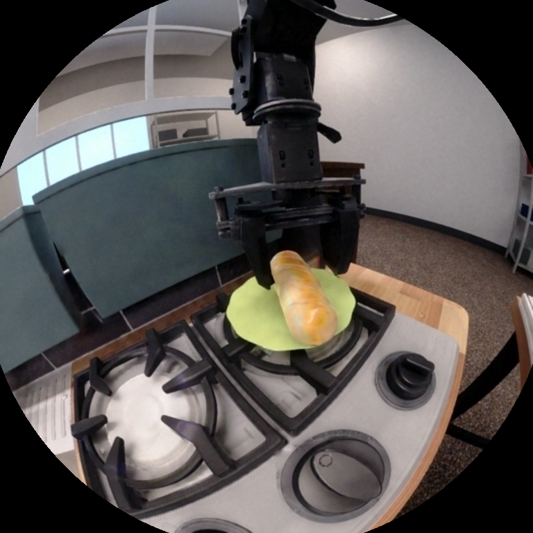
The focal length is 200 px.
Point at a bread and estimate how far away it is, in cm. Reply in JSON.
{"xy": [317, 325], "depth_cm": 10.0}
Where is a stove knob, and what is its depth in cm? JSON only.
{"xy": [416, 368], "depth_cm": 8.4}
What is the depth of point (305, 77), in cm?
7.1
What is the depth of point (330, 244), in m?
0.12
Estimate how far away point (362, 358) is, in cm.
11.1
